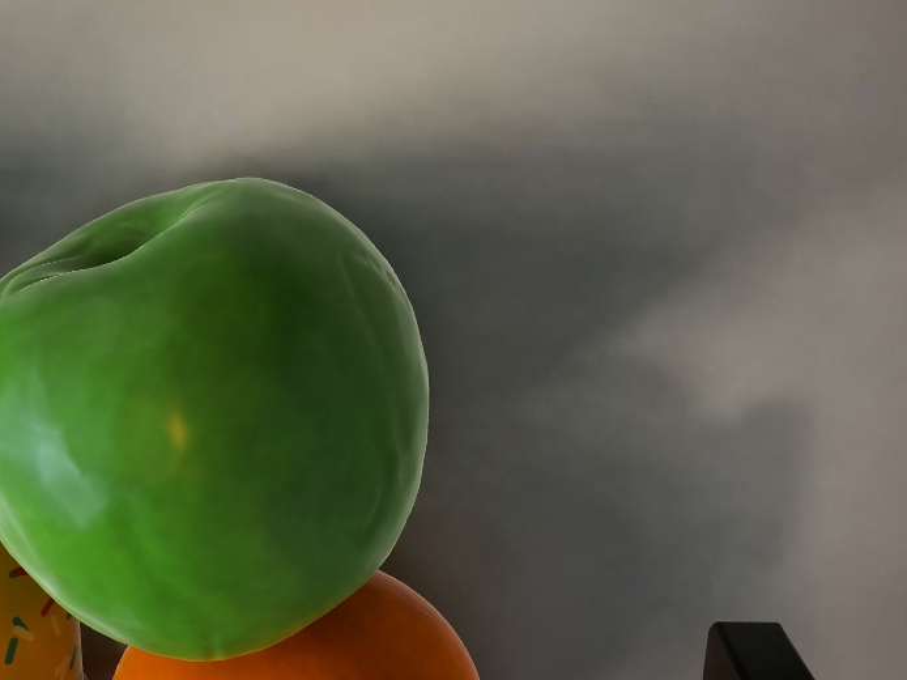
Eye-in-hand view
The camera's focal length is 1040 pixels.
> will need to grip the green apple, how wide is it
Looks like 7.2 cm.
